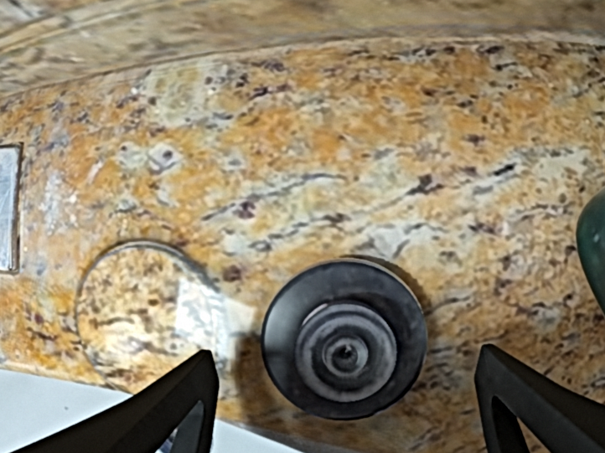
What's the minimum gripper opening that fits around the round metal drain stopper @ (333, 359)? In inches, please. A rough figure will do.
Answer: Approx. 2in
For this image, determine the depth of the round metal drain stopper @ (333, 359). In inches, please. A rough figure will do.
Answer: Approx. 4in
